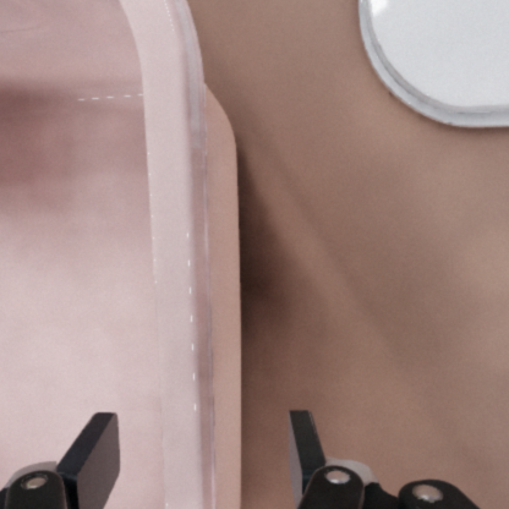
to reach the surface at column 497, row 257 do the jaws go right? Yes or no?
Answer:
yes
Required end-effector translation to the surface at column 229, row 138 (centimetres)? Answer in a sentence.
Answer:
Shift 0 centimeters to the right, 10 centimeters up and 9 centimeters forward.
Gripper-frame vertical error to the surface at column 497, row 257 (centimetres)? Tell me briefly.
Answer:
Looks like 5 centimeters up.
